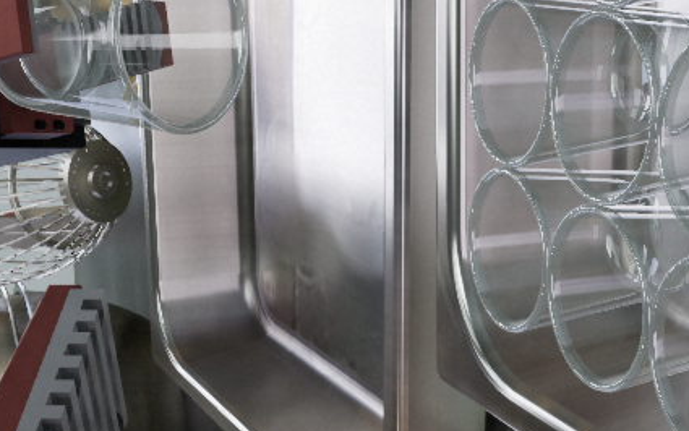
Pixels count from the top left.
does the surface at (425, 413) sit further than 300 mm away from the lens Yes.
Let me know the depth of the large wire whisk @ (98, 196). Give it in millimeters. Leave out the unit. 1195
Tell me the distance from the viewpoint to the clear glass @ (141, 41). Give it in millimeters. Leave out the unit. 371
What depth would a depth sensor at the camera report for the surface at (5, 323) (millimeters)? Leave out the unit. 1149
